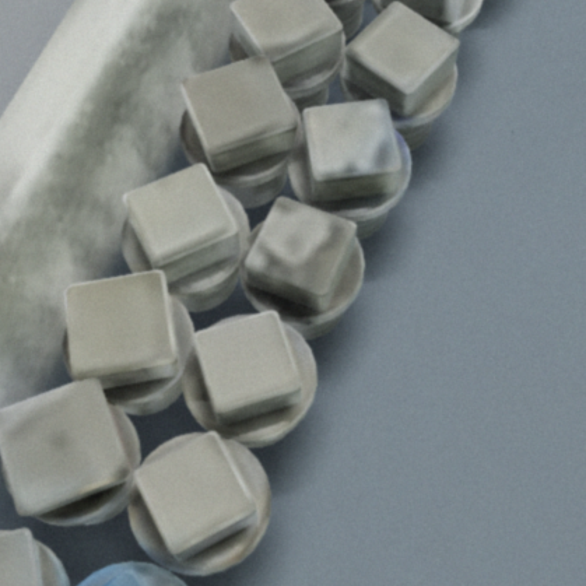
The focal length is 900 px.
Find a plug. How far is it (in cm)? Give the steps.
Pixel: (80, 434)
Edge pixels: (5, 482), (136, 433)
Span in pixels = √((136 - 5)² + (482 - 433)²) = 140 px
Actual span ≈ 2.5 cm
Distance = focal length × actual span / span in pixels = 900 × 2.5 / 140 = 16.1 cm
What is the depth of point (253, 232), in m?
0.185
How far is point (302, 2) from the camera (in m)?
0.197
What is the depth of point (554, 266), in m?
0.202
